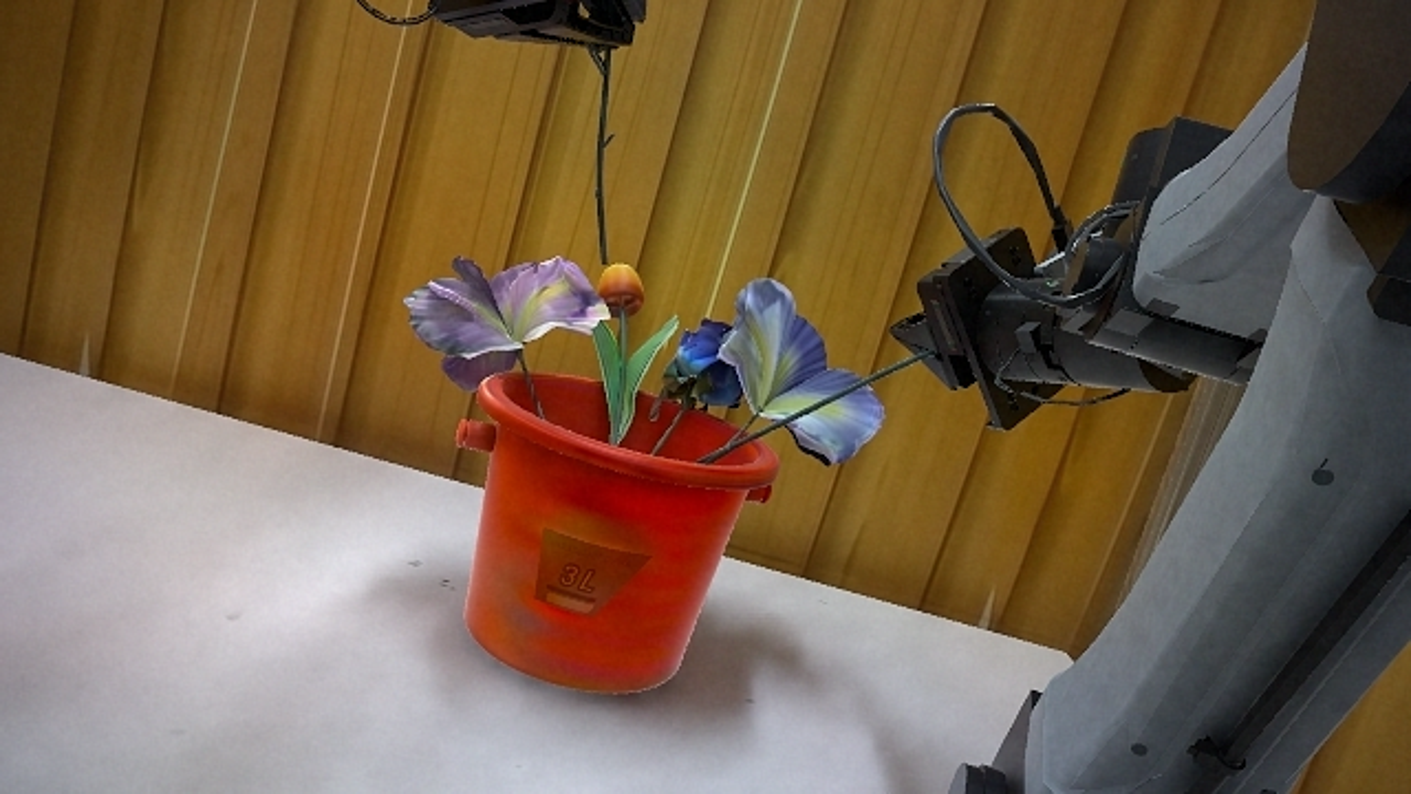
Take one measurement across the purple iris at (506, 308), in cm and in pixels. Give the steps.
Real size ≈ 10.5 cm
Opposite edges: (456, 385), (537, 262)
Apparent size = √((537 − 456)² + (385 − 262)²) = 147 px
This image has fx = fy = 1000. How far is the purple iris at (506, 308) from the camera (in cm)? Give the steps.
Distance from the camera = focal length × real size ÷ apparent size = 1000 × 10.5 ÷ 147 = 71.4 cm
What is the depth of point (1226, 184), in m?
0.339
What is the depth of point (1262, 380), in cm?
24.2
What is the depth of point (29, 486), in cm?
67.4
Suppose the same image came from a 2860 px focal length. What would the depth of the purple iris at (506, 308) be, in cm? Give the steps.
Distance from the camera = focal length × real size ÷ apparent size = 2860 × 10.5 ÷ 147 = 204.3 cm
